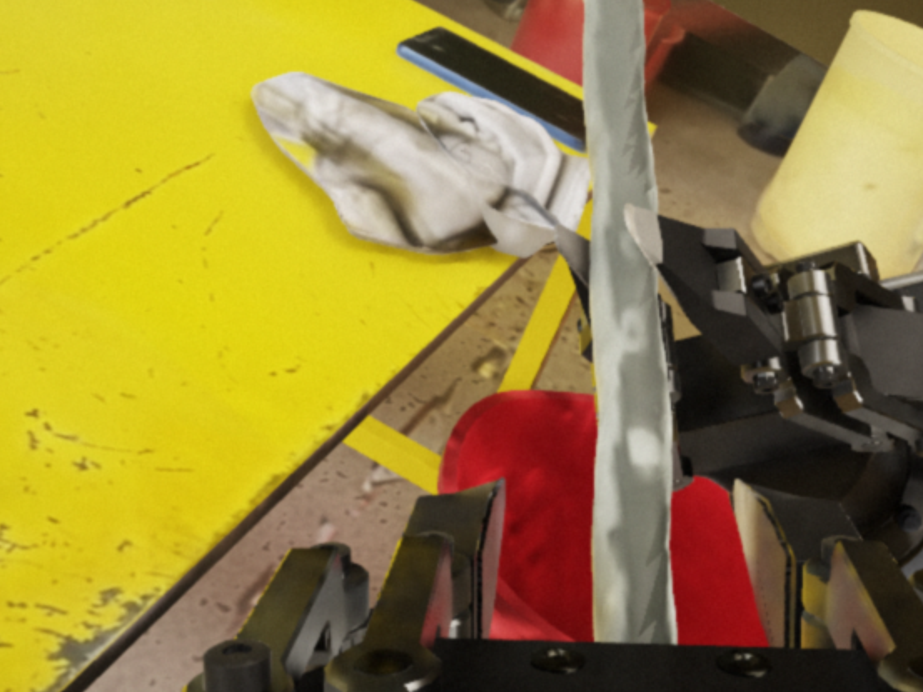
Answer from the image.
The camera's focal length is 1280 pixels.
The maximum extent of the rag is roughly 6.7 inches.
